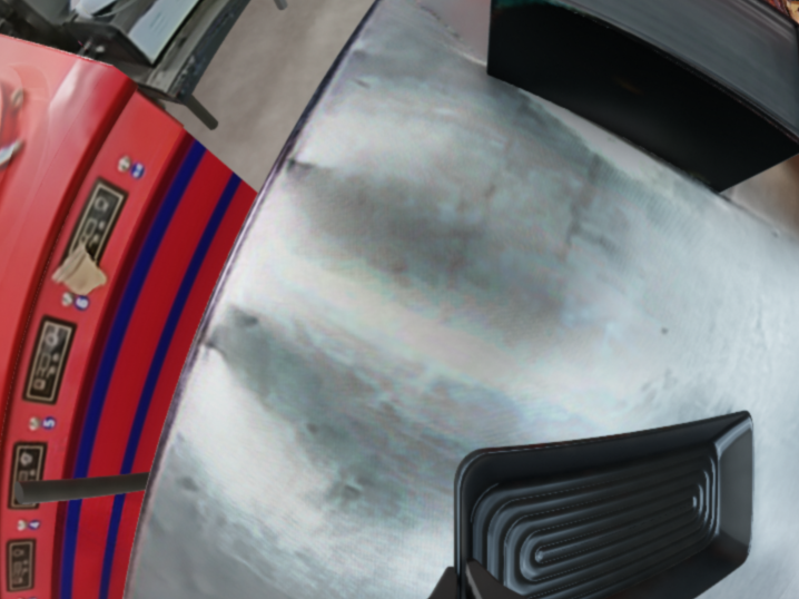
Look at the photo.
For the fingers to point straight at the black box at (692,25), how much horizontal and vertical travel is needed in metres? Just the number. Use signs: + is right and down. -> +0.125, -0.235
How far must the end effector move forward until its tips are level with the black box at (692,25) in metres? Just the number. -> 0.048
